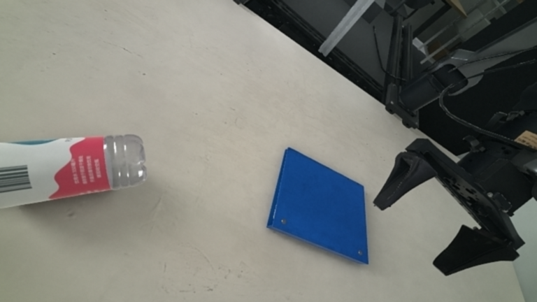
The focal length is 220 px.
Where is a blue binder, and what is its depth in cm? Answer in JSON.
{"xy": [302, 209], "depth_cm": 35.5}
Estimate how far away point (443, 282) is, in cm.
46.5
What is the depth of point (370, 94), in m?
0.749
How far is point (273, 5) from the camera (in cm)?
66.9
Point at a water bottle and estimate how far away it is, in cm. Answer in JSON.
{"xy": [21, 173], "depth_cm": 19.1}
